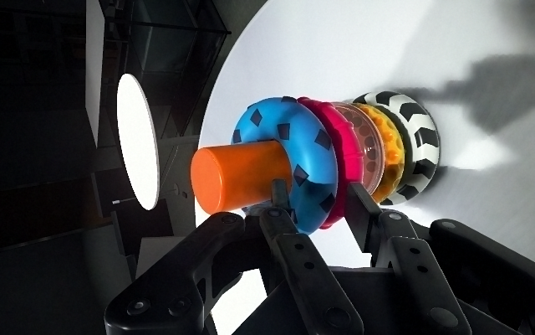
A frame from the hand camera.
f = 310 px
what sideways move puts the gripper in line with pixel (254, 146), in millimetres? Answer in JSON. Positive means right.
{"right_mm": -34}
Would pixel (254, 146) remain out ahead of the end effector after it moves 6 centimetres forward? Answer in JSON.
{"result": false}
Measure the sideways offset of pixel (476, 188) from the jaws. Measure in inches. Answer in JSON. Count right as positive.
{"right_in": 5.4}
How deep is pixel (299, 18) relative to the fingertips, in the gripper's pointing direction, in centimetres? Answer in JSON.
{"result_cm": 23.9}
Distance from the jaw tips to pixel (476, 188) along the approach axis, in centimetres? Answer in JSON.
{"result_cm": 6.1}
